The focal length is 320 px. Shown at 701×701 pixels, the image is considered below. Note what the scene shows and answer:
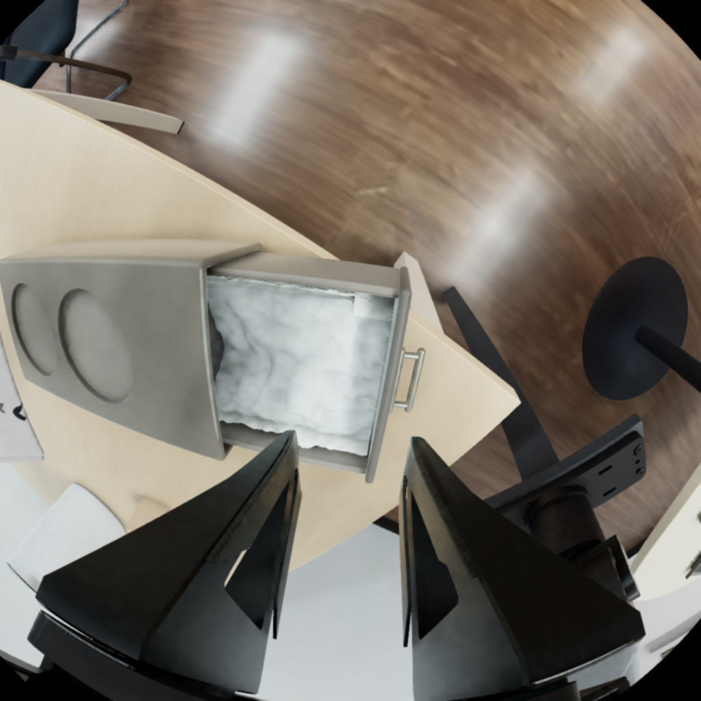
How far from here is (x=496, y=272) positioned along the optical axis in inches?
34.08

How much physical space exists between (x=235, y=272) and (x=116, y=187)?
16.5 centimetres

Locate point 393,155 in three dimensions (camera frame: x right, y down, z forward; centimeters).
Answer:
(12.1, -54.4, 77.6)

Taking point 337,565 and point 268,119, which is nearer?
point 268,119

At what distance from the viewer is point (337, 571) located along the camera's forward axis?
3.374ft

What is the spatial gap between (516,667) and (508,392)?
20.7 centimetres

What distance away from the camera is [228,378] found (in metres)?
0.186

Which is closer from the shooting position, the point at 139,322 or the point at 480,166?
the point at 139,322

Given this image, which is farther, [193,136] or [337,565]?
[337,565]

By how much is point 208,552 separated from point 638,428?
31.6 cm

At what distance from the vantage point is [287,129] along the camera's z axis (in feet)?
2.549

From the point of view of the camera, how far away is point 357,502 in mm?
272

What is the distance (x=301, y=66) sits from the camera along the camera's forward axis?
683mm

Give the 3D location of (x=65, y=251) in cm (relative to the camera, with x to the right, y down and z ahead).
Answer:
(-19.7, -6.8, 15.2)

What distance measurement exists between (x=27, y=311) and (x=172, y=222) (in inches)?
5.88

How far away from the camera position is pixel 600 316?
2.767 feet

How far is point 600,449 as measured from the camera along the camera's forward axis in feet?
0.679
